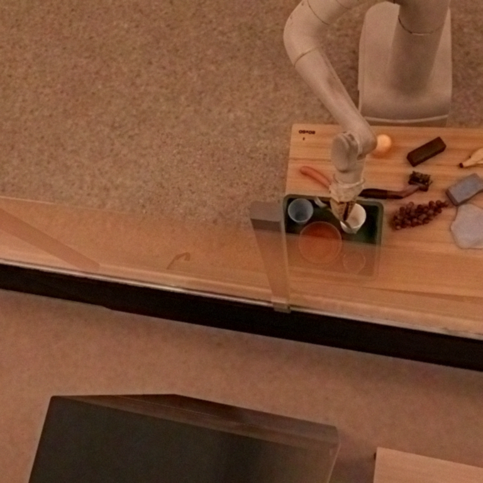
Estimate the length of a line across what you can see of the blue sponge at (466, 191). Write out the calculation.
Physical size ≈ 6.5 cm
Edges: (461, 181), (470, 198)
Apparent size = √((470 - 461)² + (198 - 181)²) = 19 px
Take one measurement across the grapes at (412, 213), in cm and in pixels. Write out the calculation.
Physical size ≈ 16.3 cm
Edges: (393, 217), (441, 209)
Apparent size = √((441 - 393)² + (217 - 209)²) = 49 px
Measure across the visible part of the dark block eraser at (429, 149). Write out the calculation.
Physical size ≈ 13.1 cm
Edges: (408, 161), (443, 142)
Apparent size = √((443 - 408)² + (161 - 142)²) = 40 px
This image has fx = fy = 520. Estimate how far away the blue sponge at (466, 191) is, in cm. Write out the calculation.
Depth = focal length · physical size / apparent size = 520 · 6.5 / 19 = 177.9 cm
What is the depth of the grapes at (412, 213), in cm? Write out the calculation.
Depth = focal length · physical size / apparent size = 520 · 16.3 / 49 = 173.0 cm
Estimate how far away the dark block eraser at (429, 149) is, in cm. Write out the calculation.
Depth = focal length · physical size / apparent size = 520 · 13.1 / 40 = 170.3 cm
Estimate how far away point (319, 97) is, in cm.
145.5
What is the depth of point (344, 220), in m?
1.615
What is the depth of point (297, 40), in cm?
143.2
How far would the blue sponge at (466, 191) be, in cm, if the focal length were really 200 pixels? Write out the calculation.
Depth = focal length · physical size / apparent size = 200 · 6.5 / 19 = 68.4 cm
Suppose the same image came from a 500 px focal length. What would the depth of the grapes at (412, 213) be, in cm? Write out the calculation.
Depth = focal length · physical size / apparent size = 500 · 16.3 / 49 = 166.3 cm
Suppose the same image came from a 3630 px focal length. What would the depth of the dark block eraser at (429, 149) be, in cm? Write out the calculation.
Depth = focal length · physical size / apparent size = 3630 · 13.1 / 40 = 1188.8 cm
